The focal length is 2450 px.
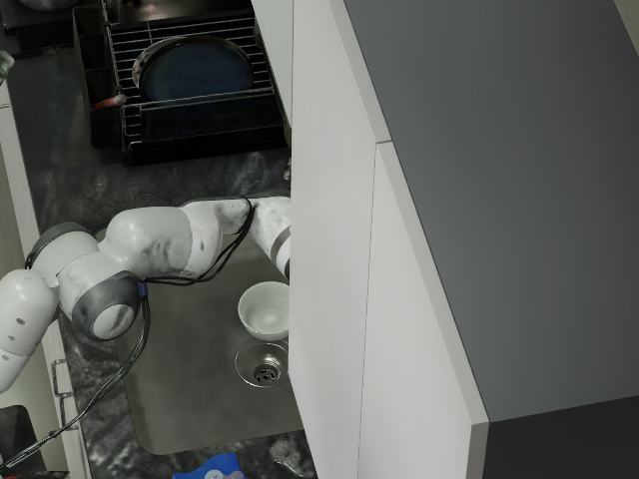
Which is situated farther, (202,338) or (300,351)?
(202,338)

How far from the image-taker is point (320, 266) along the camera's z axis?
10.581 feet

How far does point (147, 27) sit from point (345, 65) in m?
1.986

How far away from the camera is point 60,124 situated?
4625 millimetres

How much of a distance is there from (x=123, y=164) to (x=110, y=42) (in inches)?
8.99

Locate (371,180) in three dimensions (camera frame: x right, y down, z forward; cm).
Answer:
(5.9, -6.7, 277.8)

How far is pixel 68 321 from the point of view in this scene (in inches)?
170.19

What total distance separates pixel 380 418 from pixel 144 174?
1.657 metres

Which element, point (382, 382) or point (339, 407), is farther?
point (339, 407)

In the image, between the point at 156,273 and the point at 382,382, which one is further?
the point at 156,273

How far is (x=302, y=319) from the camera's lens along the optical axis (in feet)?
11.359

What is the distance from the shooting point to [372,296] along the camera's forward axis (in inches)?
113.92

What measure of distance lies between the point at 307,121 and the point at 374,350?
359 millimetres

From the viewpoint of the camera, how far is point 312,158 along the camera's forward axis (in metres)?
3.151

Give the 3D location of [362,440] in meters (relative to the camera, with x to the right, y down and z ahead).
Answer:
(0.055, 0.257, 3.130)

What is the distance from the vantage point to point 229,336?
4497 mm

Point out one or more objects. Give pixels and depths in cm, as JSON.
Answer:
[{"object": "cabinet door", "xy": [413, 314], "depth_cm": 267.1}, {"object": "cutlery basket", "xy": [94, 78], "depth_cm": 452.7}]

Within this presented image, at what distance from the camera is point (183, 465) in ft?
13.552
